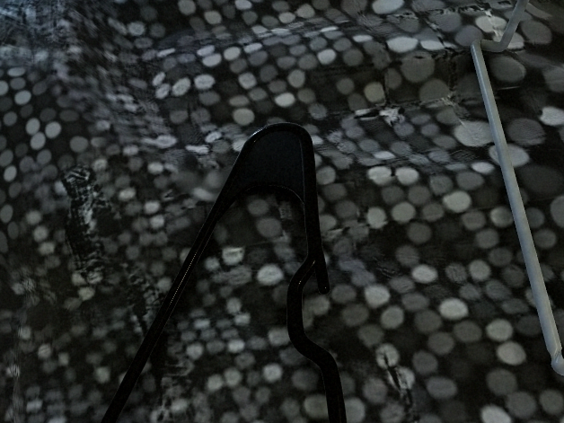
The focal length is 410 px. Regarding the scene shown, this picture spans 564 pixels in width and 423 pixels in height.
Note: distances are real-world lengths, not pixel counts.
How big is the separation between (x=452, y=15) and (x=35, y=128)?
0.28 metres

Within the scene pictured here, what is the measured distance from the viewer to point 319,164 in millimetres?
251

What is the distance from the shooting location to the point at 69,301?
24.5 centimetres

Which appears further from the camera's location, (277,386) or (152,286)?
(152,286)

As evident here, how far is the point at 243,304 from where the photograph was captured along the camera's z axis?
221 millimetres

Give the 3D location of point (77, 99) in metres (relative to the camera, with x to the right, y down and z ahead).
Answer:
(-0.118, -0.064, 0.282)

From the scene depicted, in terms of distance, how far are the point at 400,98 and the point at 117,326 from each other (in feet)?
0.73

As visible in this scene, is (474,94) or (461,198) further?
(474,94)

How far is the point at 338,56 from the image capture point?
0.29 meters

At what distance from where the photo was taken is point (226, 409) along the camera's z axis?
19.2 centimetres

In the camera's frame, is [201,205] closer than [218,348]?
No

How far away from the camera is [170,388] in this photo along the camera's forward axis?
0.677ft

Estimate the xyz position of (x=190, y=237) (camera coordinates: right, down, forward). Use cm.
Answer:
(-4.8, 1.6, 24.1)

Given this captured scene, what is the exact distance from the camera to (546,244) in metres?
0.20

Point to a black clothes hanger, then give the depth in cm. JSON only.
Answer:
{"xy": [280, 163], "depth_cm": 24.1}

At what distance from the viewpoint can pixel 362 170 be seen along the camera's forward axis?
0.24 m

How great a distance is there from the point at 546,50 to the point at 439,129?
0.10 meters

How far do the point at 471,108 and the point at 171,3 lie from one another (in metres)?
0.24
